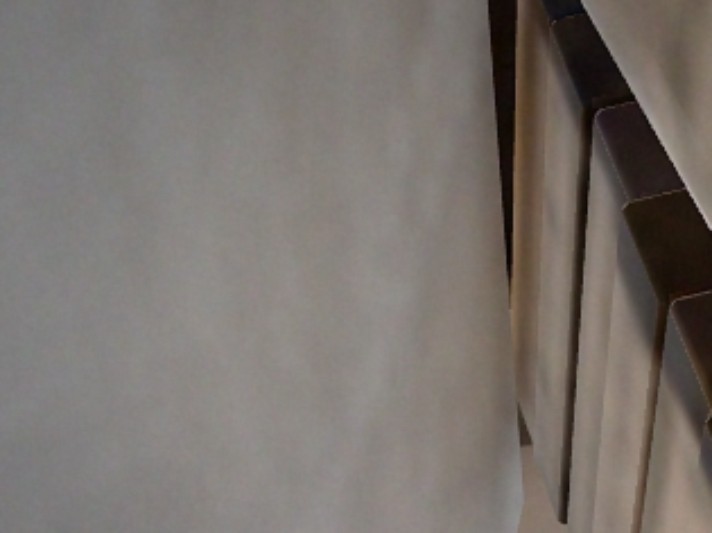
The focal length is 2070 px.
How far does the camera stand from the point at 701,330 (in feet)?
0.566

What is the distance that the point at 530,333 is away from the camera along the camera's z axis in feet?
0.808

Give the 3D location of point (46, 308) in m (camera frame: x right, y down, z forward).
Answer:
(-0.015, 0.002, 0.098)

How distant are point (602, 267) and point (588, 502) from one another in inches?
1.71

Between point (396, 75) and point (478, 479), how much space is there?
0.084m

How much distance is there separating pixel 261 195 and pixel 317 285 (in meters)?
0.019

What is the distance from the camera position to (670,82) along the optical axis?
147 mm

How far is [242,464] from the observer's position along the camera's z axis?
0.449ft

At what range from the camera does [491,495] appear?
0.250m

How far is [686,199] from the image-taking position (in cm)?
18.2

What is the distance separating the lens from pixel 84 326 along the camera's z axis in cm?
10.4

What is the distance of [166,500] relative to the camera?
12.1 centimetres

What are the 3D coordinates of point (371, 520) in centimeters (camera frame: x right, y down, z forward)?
(0.1, 2.2, 18.1)

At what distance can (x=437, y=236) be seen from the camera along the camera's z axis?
19.1 centimetres

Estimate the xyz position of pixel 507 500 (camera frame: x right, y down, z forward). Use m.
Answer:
(0.019, 0.030, 0.265)
